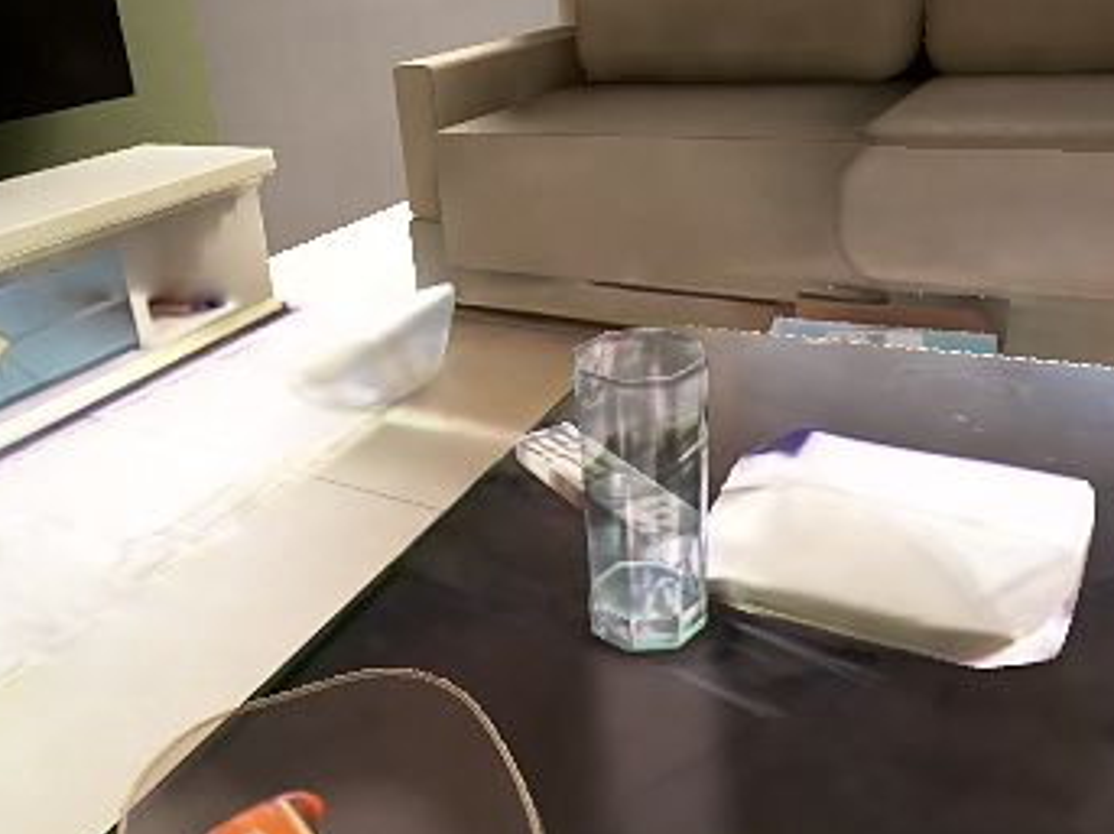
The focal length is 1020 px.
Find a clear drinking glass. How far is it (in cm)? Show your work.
Location: (641, 429)
Edges: (637, 327), (658, 648)
Size in the image = √((658 − 637)² + (648 − 327)²) = 322 px
Real size ≈ 15.9 cm
Depth = focal length × real size ÷ size in the image = 1020 × 15.9 ÷ 322 = 50.4 cm
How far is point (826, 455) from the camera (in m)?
0.544
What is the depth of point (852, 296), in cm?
159.5
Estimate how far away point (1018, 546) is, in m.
0.468
